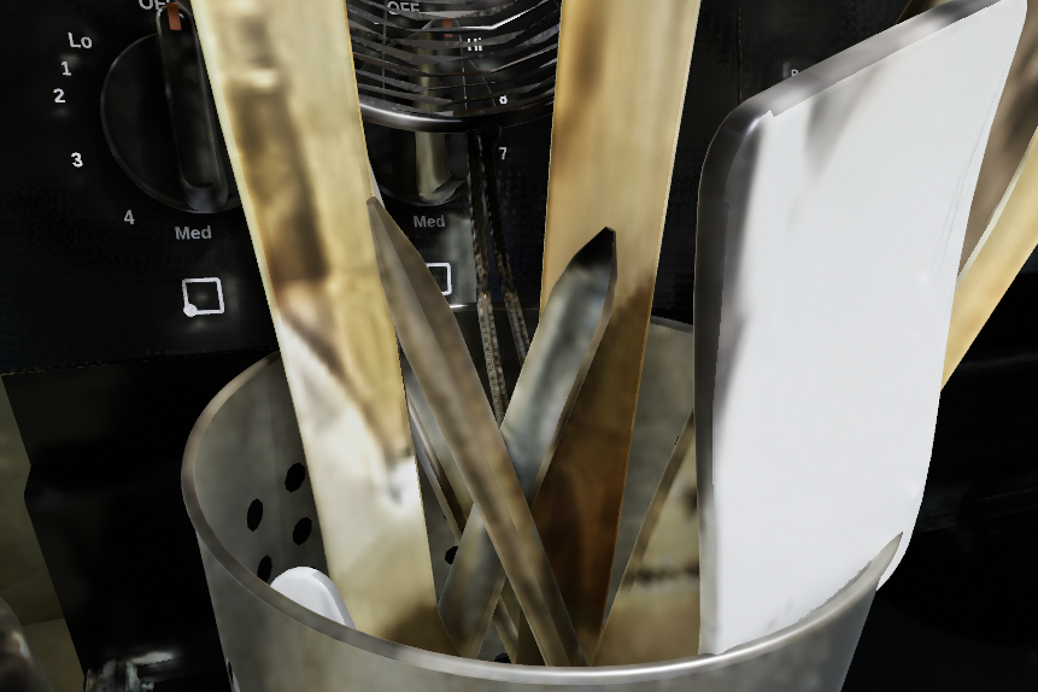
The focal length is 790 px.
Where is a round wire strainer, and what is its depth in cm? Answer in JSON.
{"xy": [392, 112], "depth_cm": 17.5}
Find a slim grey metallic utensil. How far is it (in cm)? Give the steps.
Position in the image: (576, 326)
Edges: (528, 351), (585, 375)
Size in the image = sqrt((585 - 528)^2 + (375 - 351)^2) = 62 px
Actual size ≈ 1.2 cm
Distance = focal length * actual size / size in the image = 790 * 1.2 / 62 = 15.3 cm
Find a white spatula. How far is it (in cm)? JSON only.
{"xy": [816, 427], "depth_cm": 8.2}
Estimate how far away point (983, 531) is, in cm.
44.9
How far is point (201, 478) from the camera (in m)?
0.14
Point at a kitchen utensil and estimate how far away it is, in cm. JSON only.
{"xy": [412, 281], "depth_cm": 8.2}
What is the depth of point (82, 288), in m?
0.23
